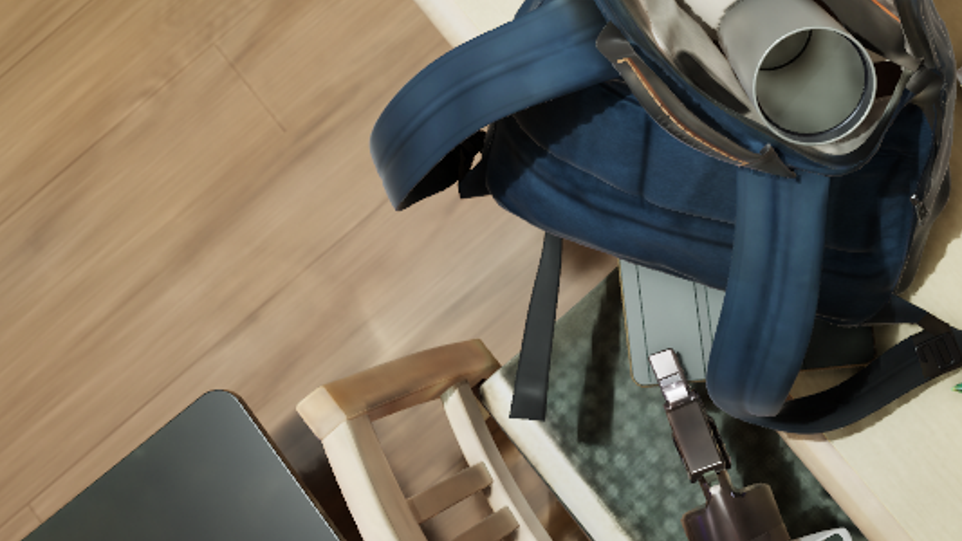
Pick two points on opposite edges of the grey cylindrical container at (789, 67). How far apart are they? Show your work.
Real size ≈ 7.7 cm
Opposite edges: (752, 105), (836, 21)
Size in the image = √((836 − 752)² + (105 − 21)²) = 119 px
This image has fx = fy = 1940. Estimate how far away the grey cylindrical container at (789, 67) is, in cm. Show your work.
Distance = focal length × real size ÷ size in the image = 1940 × 7.7 ÷ 119 = 125.5 cm
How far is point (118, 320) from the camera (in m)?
2.442
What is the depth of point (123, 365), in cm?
243.1
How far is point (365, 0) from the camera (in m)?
2.461
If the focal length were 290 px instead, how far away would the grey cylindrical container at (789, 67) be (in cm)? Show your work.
Distance = focal length × real size ÷ size in the image = 290 × 7.7 ÷ 119 = 18.8 cm
